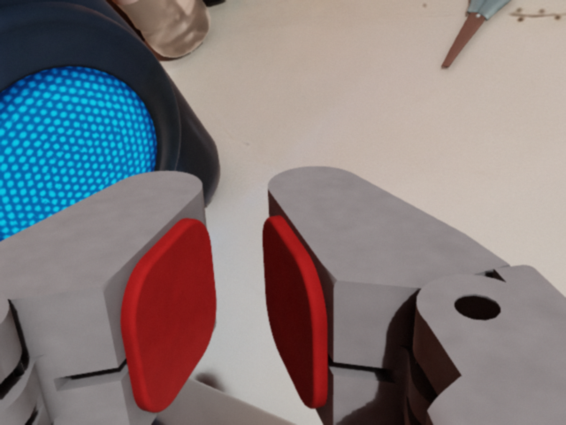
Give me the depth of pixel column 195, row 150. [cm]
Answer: Looks like 56.6 centimeters.
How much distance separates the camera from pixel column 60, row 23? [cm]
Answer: Around 41.9 centimeters.
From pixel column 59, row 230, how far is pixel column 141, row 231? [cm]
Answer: roughly 1.5 centimeters
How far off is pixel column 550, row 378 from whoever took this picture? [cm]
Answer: About 6.9 centimeters from the camera.
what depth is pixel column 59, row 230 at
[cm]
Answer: It's 10.8 centimeters away.
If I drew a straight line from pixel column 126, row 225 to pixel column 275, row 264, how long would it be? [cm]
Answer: Roughly 2.8 centimeters in a straight line.
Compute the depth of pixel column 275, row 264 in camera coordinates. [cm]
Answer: I'd estimate 11.5 centimeters.
